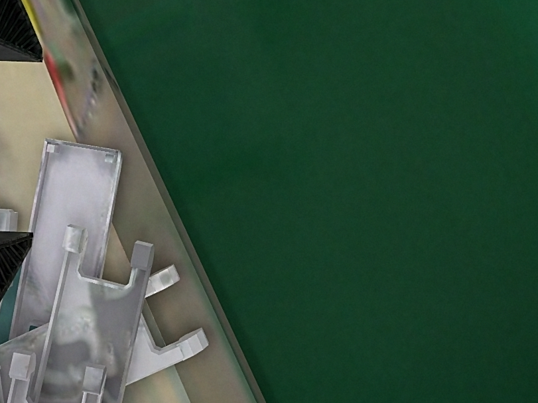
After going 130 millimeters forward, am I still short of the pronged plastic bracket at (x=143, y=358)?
No.

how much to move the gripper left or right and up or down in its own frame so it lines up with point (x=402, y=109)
Aligning the claw with point (x=402, y=109) in gripper coordinates takes 151 millimeters right and 19 millimeters up.

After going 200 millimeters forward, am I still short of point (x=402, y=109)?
No.

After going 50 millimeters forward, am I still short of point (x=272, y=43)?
Yes.

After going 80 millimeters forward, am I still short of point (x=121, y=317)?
No.

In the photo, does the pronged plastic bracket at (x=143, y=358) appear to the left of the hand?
No.

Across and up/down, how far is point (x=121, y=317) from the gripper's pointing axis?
The in-plane displacement from the gripper axis to point (x=121, y=317) amounts to 25 millimeters right and 73 millimeters down.

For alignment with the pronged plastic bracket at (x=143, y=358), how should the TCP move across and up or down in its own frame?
The gripper should go 34 millimeters right and 90 millimeters down.

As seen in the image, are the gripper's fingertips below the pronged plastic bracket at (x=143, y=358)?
No.

